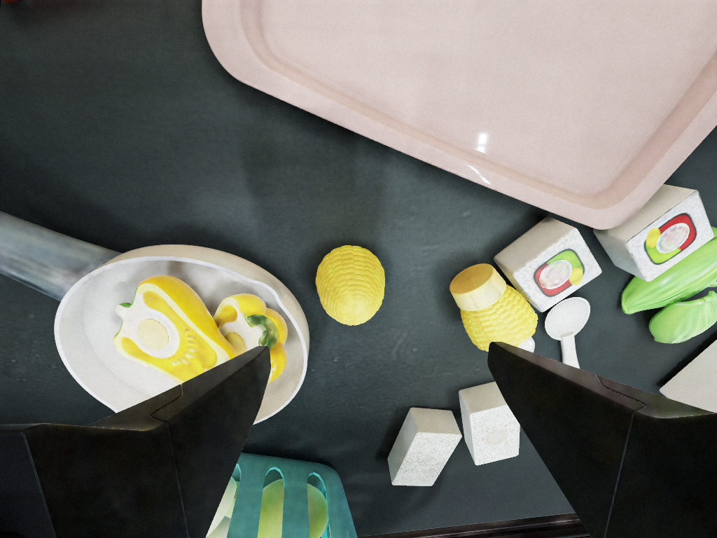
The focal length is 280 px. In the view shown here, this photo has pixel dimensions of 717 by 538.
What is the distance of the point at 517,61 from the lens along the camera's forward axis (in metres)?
0.12

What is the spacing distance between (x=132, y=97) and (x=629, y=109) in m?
0.22

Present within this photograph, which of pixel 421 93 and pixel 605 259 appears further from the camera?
pixel 605 259

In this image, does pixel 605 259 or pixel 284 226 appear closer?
pixel 284 226

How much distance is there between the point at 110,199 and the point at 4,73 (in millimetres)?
53

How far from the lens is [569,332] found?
198 millimetres

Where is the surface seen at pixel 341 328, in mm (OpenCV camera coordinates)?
(-11, 38, 182)

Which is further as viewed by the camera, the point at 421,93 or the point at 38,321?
the point at 38,321

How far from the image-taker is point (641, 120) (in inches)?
5.42

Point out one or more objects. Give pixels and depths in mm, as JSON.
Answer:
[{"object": "white sushi slice", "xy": [632, 251], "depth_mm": 149}, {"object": "green toy vegetable", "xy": [669, 323], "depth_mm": 181}, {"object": "yellow ridged toy food", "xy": [353, 268], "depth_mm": 137}, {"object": "white block", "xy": [538, 260], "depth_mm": 146}]

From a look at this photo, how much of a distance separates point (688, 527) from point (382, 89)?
0.15 m

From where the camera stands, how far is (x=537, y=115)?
0.13m

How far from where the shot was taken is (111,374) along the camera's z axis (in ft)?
0.53

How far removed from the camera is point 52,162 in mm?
125

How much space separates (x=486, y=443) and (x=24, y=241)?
0.29m

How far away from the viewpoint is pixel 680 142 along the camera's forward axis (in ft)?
0.44

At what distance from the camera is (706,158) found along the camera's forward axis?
153 millimetres

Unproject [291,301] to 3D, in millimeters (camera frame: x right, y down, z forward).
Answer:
(-34, 16, 142)
